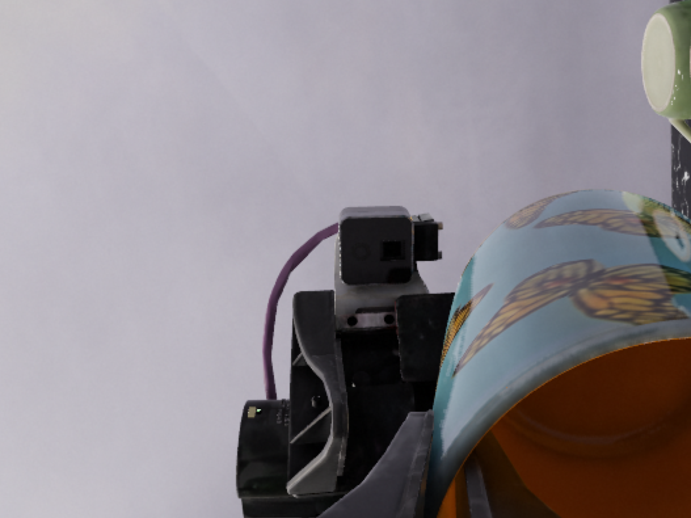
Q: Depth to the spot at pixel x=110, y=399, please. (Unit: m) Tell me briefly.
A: From where the picture was taken, the spot at pixel x=110, y=399 is about 0.893 m away.
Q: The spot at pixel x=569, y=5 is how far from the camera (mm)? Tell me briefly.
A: The spot at pixel x=569, y=5 sits 736 mm from the camera.
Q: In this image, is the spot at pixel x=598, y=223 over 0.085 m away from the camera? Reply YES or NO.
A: YES
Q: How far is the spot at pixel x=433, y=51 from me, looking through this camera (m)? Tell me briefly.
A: Along the camera's viewing axis, the spot at pixel x=433, y=51 is 0.761 m out.
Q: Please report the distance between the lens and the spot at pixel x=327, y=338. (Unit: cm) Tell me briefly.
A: Relative to the camera, the spot at pixel x=327, y=338 sits at a depth of 35.9 cm.
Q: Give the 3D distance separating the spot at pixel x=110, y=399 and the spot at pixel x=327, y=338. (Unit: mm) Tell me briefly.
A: Straight-line distance, the spot at pixel x=110, y=399 to the spot at pixel x=327, y=338: 604 mm.
